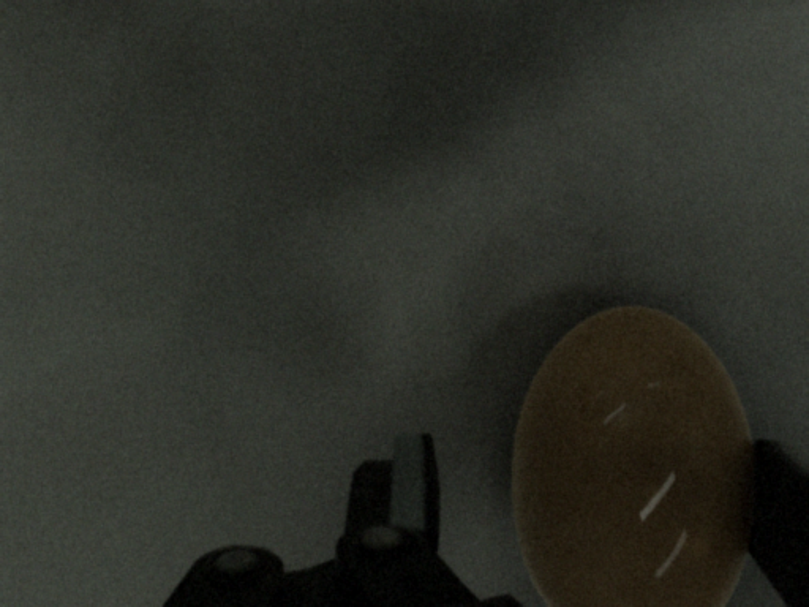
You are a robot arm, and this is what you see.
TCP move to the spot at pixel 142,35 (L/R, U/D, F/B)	0.085 m left, 0.080 m up and 0.024 m forward
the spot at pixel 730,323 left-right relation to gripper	Right
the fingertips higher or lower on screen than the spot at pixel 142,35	Lower
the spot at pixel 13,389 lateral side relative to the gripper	Left
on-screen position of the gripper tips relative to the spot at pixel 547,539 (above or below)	Above
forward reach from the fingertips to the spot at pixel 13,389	0.025 m
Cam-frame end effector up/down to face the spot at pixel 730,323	Up
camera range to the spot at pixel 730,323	0.183 m
